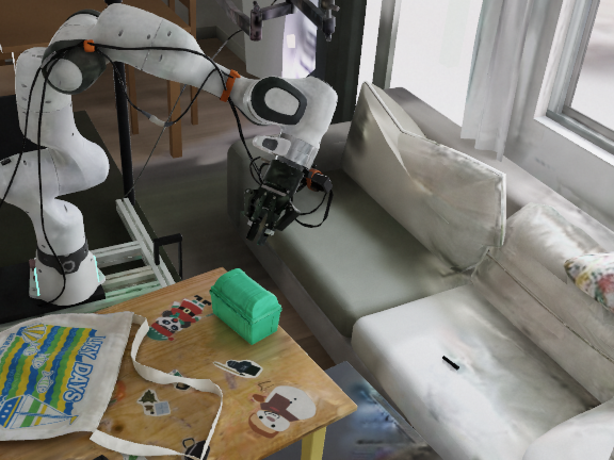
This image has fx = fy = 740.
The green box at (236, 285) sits 1.49 m from the camera.
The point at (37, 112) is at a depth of 1.49 m.
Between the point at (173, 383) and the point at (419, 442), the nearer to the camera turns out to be the point at (173, 383).
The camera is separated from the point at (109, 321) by 1.50 m.
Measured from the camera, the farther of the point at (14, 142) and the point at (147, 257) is the point at (14, 142).
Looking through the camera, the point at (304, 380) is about 1.42 m away.
